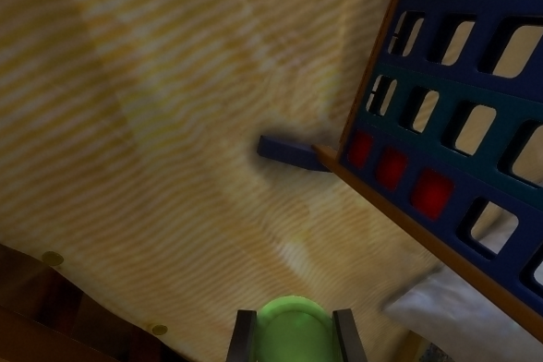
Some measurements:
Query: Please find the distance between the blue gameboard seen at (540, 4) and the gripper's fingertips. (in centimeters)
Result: roughly 15.6 cm
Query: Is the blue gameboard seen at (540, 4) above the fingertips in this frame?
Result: yes
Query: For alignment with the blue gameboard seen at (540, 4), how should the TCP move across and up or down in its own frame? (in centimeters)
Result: right: 9.5 cm; up: 11.5 cm
